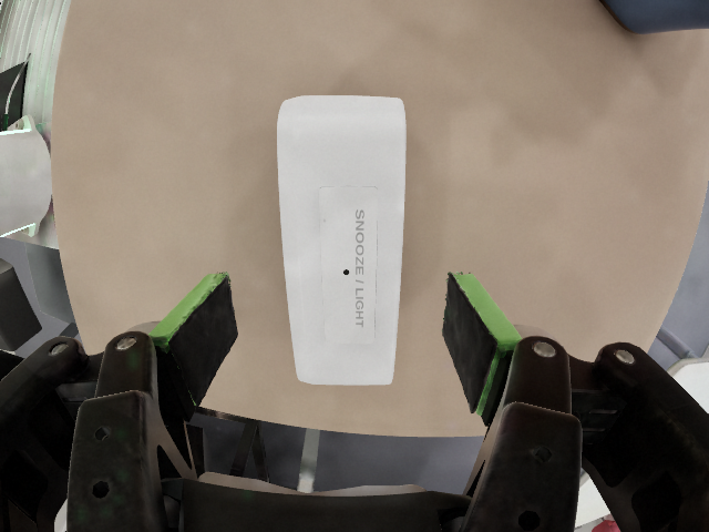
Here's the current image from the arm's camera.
Is the tool tip left of the surface at (559, 37)? Yep.
Is the gripper currently to the right of the surface at (98, 278), so that it must move left? Yep.
In the wrist camera, up or down from the end effector centerline, how far is the surface at (559, 37)? Measure in inches. Roughly is fine. Up 5 inches.
is it lined up with the white digital clock near (316, 167) within 1 inch or not Nope.
how much the gripper must go left-right, up-down and front-back for touching the surface at (520, 38)? Measure in inches. Roughly is fine. Right 4 inches, then up 5 inches, then forward 3 inches.
